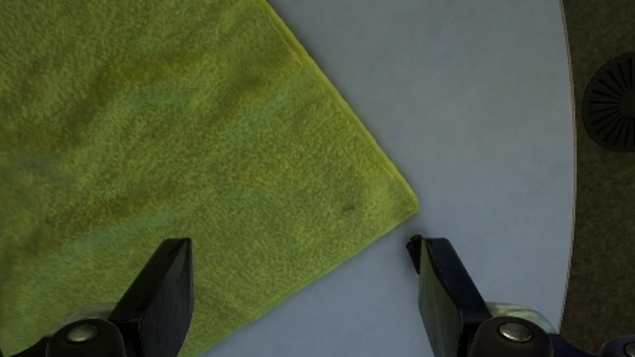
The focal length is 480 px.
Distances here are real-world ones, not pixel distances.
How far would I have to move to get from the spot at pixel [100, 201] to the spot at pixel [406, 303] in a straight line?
The real-world distance between the spot at pixel [100, 201] and the spot at pixel [406, 303] is approximately 242 millimetres.
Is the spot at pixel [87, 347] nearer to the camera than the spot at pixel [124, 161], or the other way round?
Of the spot at pixel [124, 161] and the spot at pixel [87, 347], the lower depth value goes to the spot at pixel [87, 347].
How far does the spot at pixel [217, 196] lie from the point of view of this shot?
The distance from the camera to the spot at pixel [217, 196] comes out to 348 millimetres.
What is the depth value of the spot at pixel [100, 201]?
Measured from the camera, the spot at pixel [100, 201] is 346 millimetres away.
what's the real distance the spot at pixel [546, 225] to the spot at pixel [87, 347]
The distance of the spot at pixel [546, 225] from the spot at pixel [87, 347] is about 351 millimetres.
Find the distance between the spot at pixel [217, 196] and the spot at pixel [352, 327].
In the real scene, the spot at pixel [217, 196] and the spot at pixel [352, 327] are separated by 148 millimetres, point to point.
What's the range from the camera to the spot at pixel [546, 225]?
From the lens, the spot at pixel [546, 225] is about 360 millimetres away.
